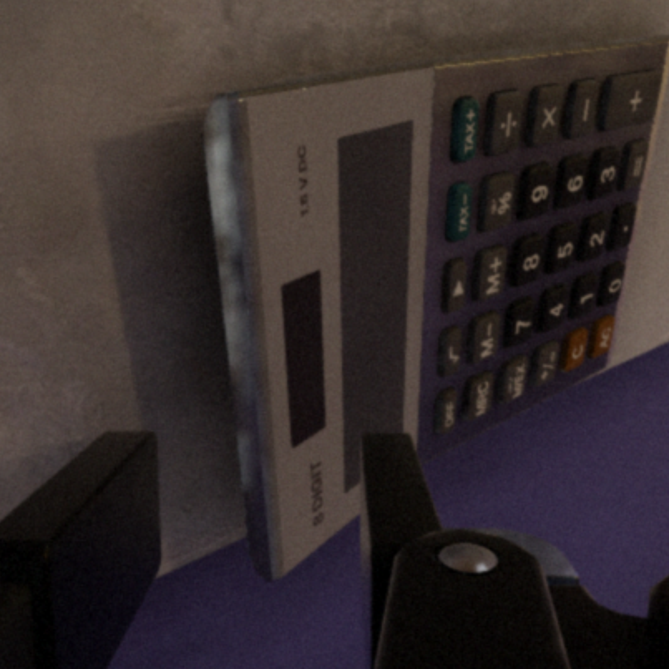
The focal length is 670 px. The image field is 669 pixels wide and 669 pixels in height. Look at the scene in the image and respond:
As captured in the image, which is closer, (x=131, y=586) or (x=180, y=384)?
(x=131, y=586)

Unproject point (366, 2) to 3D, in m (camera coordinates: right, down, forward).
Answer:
(0.006, -0.066, 0.134)

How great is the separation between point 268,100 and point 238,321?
0.036 m

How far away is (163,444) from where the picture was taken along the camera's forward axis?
146 millimetres

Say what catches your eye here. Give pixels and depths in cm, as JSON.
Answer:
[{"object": "grey calculator", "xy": [409, 306], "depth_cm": 15.0}]

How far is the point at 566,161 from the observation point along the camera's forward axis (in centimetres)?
16.4

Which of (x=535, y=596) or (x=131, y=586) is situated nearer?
(x=535, y=596)

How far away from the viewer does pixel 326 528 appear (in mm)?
151

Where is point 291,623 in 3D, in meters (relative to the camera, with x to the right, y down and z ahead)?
(-0.011, 0.076, 0.175)

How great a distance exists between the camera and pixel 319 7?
129mm

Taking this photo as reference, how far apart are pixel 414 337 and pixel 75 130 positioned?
3.25 inches

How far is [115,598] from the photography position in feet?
0.257

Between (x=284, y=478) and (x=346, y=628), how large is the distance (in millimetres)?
63

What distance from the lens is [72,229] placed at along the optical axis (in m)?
0.119

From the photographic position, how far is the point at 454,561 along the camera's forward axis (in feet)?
0.167

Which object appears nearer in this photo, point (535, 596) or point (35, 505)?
point (535, 596)

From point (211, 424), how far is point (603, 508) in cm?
12.9

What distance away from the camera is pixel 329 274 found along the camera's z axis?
0.412 feet
